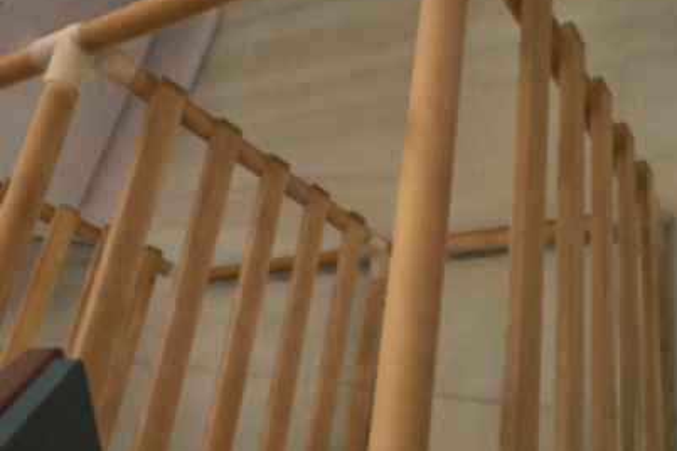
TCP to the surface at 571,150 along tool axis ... 23.5cm
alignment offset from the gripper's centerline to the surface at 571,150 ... right by 7.0cm; down by 3.1cm
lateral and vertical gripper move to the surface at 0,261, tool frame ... left by 21.2cm; down by 8.7cm
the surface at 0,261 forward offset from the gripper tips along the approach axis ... 22.9cm
